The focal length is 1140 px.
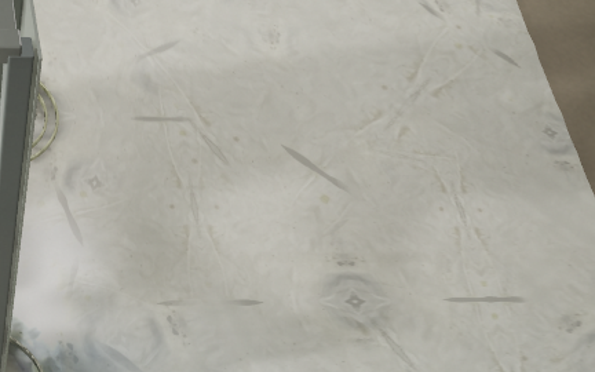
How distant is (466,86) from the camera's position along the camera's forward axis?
2635 mm

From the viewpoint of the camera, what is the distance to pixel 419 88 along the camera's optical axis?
8.474 ft

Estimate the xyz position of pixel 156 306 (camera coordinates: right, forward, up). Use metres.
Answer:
(-0.256, 2.038, -0.218)

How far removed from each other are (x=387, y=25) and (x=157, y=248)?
885mm

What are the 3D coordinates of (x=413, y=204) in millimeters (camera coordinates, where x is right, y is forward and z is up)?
(239, 2367, -40)

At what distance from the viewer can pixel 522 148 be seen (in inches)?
100.86

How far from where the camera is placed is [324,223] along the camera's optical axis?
2269 millimetres

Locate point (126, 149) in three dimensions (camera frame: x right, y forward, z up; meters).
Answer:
(-0.340, 2.243, 0.072)

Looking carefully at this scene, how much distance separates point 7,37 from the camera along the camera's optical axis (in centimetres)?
89.8

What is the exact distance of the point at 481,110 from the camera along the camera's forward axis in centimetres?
259.9

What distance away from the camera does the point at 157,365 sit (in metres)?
1.96

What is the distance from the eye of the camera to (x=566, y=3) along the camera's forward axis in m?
2.93

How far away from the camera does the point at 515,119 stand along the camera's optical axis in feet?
8.57
